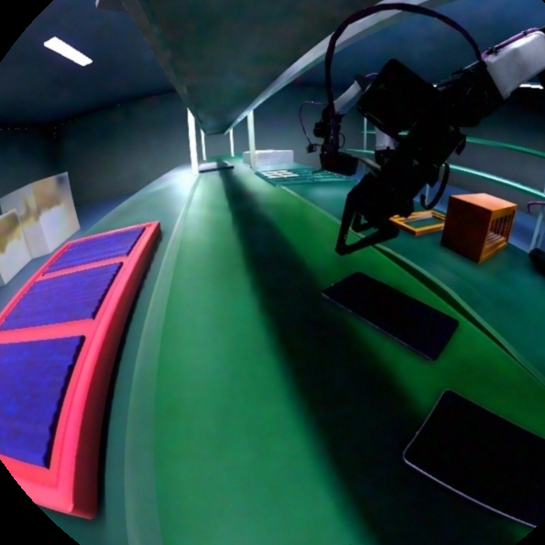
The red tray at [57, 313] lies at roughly 25.3 centimetres from the camera.
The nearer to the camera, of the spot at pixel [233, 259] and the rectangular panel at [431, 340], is the rectangular panel at [431, 340].
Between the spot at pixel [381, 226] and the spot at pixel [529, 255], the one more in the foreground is the spot at pixel [381, 226].
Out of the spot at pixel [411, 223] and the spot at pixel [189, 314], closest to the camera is the spot at pixel [189, 314].
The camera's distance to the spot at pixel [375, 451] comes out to 14.2 centimetres.
